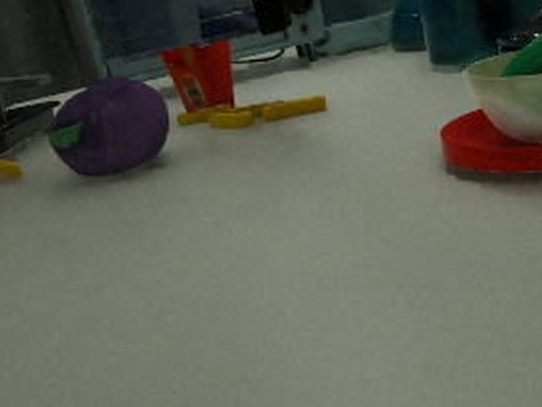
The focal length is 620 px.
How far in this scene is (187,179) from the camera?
385 millimetres

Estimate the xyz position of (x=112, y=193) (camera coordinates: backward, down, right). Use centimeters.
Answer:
(-39.4, -0.6, -10.0)

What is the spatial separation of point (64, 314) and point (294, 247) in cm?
8.9

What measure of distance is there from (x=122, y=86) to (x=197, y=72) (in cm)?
16.8

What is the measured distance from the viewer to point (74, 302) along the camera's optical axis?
0.239 metres

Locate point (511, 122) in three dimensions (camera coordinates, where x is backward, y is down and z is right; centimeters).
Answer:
(-25.6, -3.4, 10.1)

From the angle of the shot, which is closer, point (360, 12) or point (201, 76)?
point (201, 76)

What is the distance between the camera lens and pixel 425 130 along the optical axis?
0.372 meters

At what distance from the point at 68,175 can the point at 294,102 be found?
187 mm

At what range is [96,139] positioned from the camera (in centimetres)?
43.1

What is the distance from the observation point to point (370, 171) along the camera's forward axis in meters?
0.316

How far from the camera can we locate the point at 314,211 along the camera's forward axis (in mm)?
277

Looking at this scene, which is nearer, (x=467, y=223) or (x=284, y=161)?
(x=467, y=223)

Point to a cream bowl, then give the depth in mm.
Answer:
(537, 108), 241 mm

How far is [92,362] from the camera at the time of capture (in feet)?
0.629

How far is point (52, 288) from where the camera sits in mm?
259

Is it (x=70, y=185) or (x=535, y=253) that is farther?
(x=70, y=185)

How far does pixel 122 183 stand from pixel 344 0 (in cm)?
67.0

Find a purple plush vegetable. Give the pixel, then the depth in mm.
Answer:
(110, 112), 419 mm

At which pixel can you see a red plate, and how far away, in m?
[463,147], 0.271 m
